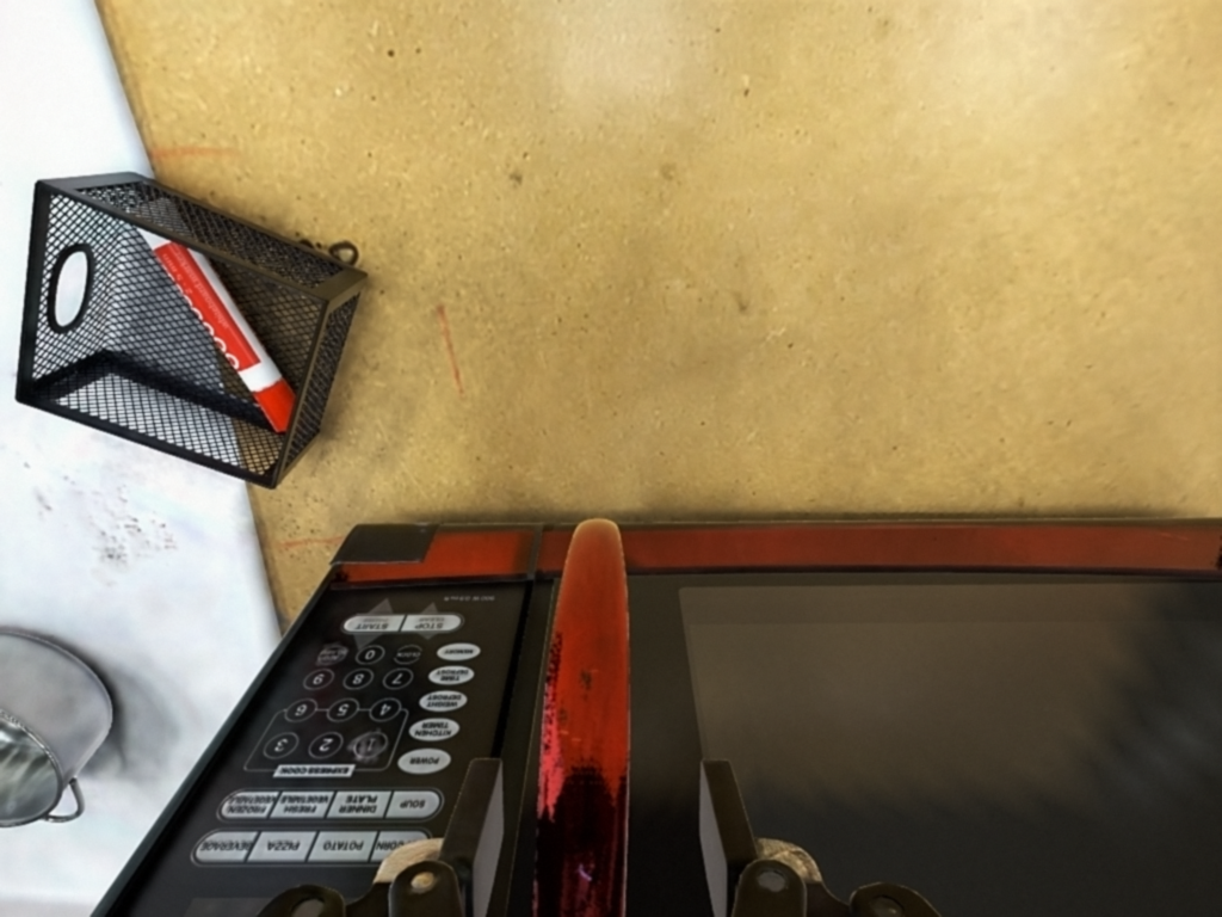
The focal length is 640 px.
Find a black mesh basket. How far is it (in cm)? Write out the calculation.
Position in the image: (292, 442)
Opposite edges: (131, 441), (212, 205)
Apparent size = sqrt((212 - 131)^2 + (441 - 205)^2) = 250 px
True size ≈ 11.4 cm
Distance = focal length * true size / apparent size = 640 * 11.4 / 250 = 29.2 cm
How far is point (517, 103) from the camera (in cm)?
28.9
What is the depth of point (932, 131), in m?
0.292
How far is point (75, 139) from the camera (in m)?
0.293
